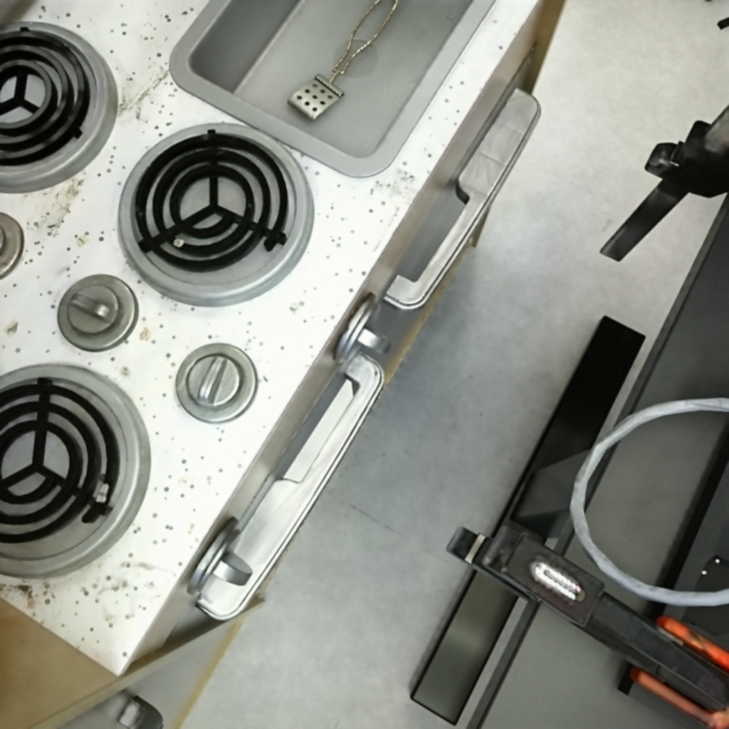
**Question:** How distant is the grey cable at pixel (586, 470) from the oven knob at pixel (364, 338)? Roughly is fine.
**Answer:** 10 in

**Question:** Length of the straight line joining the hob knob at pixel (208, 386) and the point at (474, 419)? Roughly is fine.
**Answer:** 25 in

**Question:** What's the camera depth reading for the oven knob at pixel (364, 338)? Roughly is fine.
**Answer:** 20 in

